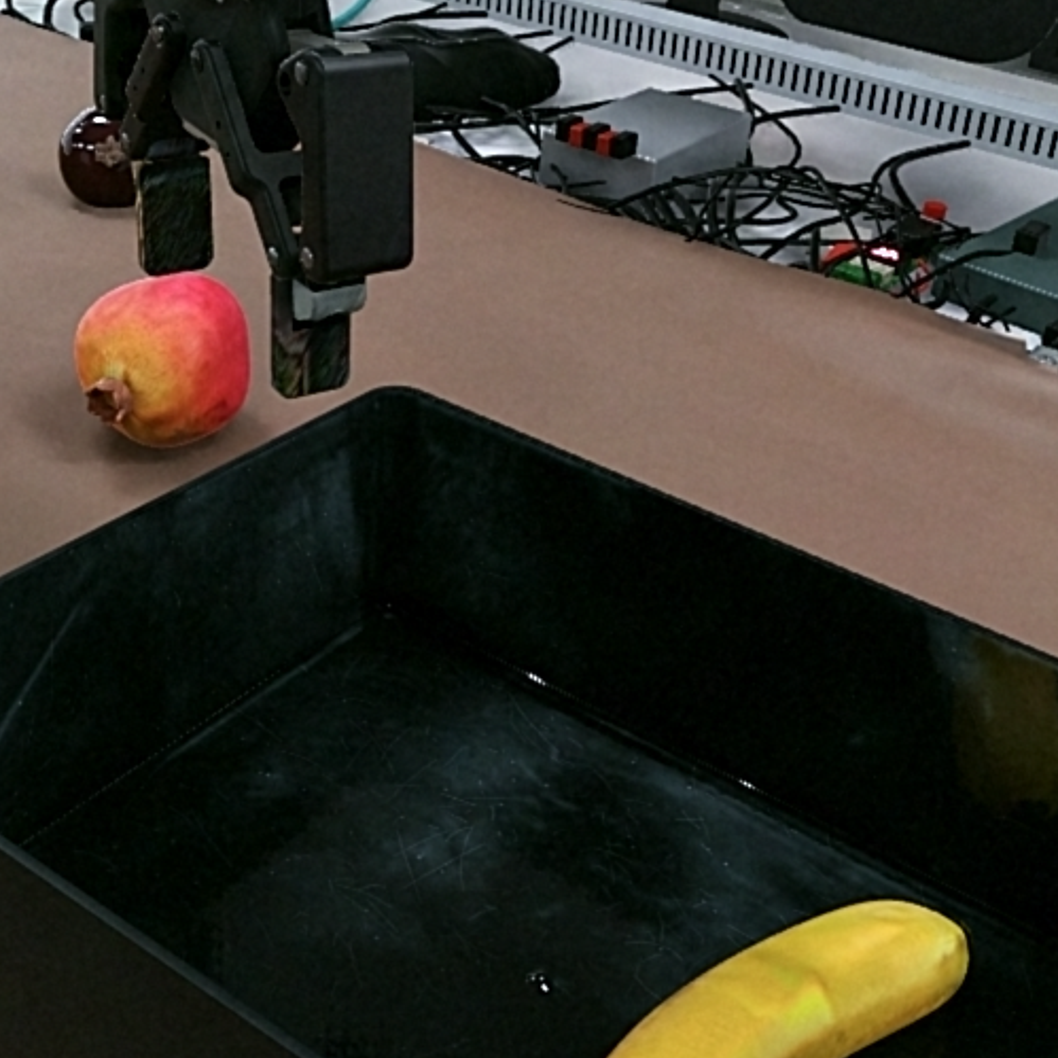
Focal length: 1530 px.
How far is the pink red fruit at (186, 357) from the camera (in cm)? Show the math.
Physical size ≈ 7.5 cm
Endpoints: (78, 375), (249, 348)
Size in pixels = √((249 - 78)² + (375 - 348)²) = 173 px
Distance = focal length × physical size / size in pixels = 1530 × 7.5 / 173 = 66.3 cm
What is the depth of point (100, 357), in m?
0.663
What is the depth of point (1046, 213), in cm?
108.3
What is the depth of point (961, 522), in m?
0.716
